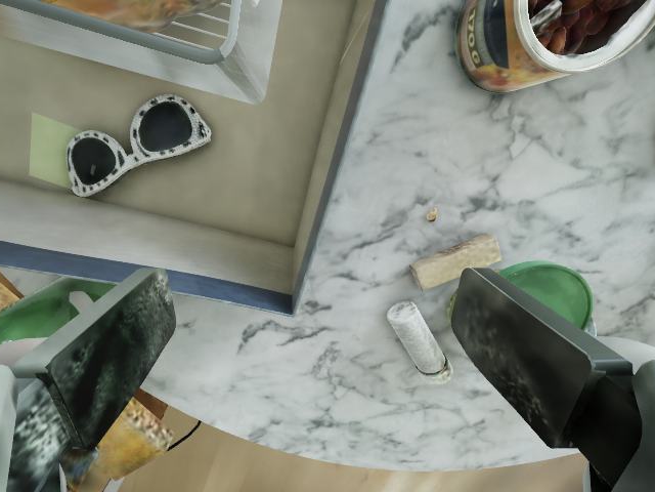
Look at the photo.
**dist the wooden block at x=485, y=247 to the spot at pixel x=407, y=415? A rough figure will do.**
22 cm

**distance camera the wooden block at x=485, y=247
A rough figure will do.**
26 cm

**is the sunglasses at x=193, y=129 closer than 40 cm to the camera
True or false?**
True

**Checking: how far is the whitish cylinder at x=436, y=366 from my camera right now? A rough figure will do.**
27 cm

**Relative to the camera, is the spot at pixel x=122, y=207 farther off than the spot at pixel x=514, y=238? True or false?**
False

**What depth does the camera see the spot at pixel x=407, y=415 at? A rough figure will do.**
34 cm

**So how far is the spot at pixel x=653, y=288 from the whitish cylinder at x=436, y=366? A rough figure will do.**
24 cm

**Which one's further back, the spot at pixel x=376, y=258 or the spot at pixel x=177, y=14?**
The spot at pixel x=376, y=258

